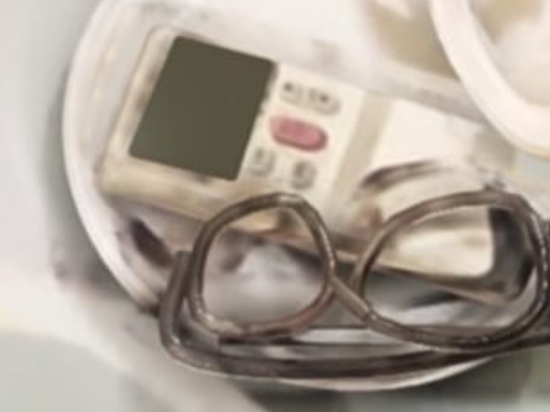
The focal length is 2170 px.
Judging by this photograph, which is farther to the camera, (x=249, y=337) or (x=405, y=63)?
(x=405, y=63)

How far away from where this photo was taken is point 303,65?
29.39 inches

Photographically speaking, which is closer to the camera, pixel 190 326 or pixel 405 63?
pixel 190 326

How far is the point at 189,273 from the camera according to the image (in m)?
0.684

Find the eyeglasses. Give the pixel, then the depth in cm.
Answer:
(504, 339), 67.9 cm

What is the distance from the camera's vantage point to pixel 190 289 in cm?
68.2

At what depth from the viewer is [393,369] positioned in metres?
0.679

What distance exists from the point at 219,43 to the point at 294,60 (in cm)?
3.3

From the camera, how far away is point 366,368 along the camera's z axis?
2.226ft

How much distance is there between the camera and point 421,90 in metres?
0.744

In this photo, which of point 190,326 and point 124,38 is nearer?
point 190,326

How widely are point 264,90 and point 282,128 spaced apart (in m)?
0.015

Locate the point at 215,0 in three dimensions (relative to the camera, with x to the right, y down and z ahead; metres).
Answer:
(-0.021, -0.071, 0.756)

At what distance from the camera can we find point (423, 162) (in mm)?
710

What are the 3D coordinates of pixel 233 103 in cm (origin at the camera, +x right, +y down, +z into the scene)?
(-1.4, -3.4, 71.6)

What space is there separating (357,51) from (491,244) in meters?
0.093

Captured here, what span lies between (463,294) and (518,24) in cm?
9.4

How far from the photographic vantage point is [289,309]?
27.93 inches
